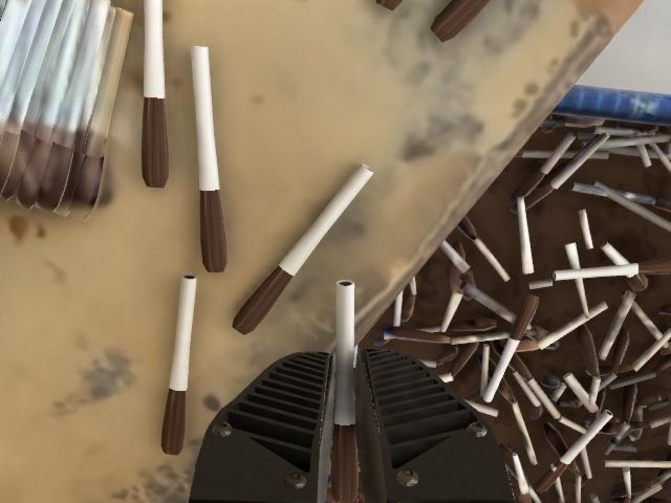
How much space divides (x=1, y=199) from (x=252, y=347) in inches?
3.47

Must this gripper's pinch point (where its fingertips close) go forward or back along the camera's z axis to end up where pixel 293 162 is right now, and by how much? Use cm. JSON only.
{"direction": "forward", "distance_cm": 2.1}

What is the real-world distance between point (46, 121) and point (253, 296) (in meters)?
0.077

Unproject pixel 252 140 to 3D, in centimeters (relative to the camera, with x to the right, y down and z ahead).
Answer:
(-2.4, -3.2, 19.4)

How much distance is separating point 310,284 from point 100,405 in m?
0.084

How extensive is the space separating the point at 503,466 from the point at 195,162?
0.122 m

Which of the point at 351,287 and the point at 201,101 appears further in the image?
the point at 201,101

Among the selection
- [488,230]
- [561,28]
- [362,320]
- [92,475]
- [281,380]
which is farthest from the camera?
[488,230]

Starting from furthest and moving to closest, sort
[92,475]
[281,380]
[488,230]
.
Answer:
[488,230] → [92,475] → [281,380]

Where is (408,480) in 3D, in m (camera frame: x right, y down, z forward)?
(0.013, 0.040, 0.118)

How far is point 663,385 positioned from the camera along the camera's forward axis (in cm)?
37.0

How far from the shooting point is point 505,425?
392mm

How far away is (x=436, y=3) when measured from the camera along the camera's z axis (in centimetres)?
18.1

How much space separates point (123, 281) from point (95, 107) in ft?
0.179

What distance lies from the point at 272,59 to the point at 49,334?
113mm

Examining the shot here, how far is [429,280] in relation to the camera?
14.66 inches

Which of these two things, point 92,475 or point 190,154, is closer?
point 190,154

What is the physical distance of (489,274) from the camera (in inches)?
14.21

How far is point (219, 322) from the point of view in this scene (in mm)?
214

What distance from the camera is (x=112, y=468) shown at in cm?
23.3

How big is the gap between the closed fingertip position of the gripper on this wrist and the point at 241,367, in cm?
5.5

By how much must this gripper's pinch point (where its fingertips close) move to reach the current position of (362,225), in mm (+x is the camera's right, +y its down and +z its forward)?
(6, -43, 27)

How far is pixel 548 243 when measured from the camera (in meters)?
0.349

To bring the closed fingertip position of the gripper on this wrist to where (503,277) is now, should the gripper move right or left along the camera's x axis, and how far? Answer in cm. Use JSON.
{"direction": "right", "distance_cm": 8.2}

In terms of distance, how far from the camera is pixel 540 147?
0.348 m

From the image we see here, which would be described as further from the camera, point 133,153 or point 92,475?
point 92,475

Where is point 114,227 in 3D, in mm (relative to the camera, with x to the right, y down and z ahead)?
(-67, -7, 203)
